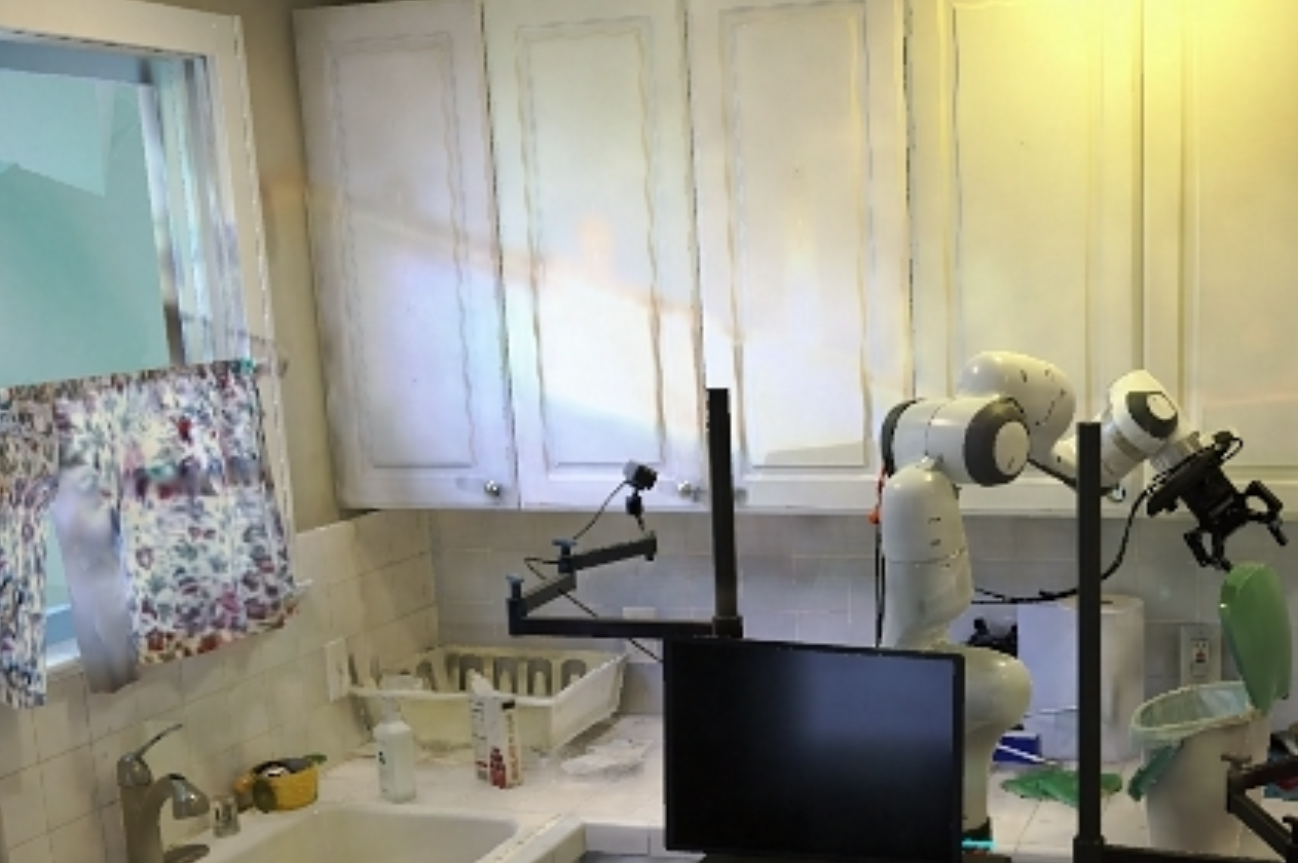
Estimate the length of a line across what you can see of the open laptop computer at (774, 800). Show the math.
Physical span ~ 36.9 cm
Opposite edges: (663, 792), (961, 814)
Span in pixels = sqrt((961 - 663)**2 + (814 - 792)**2) = 299 px
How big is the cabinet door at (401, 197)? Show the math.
Physical span ~ 90.6 cm
Opposite edges: (387, 3), (425, 508)
Span in pixels = sqrt((425 - 387)**2 + (508 - 3)**2) = 506 px
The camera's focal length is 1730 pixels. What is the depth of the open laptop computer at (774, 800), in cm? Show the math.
Distance from the camera = focal length * physical span / span in pixels = 1730 * 36.9 / 299 = 213.5 cm
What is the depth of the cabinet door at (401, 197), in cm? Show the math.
Distance from the camera = focal length * physical span / span in pixels = 1730 * 90.6 / 506 = 309.8 cm
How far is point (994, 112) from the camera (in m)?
2.791
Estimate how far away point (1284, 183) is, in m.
2.679
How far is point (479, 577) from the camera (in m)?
3.612
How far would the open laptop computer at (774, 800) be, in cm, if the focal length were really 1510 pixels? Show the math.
Distance from the camera = focal length * physical span / span in pixels = 1510 * 36.9 / 299 = 186.4 cm
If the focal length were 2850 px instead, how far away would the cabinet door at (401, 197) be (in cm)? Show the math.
Distance from the camera = focal length * physical span / span in pixels = 2850 * 90.6 / 506 = 510.3 cm
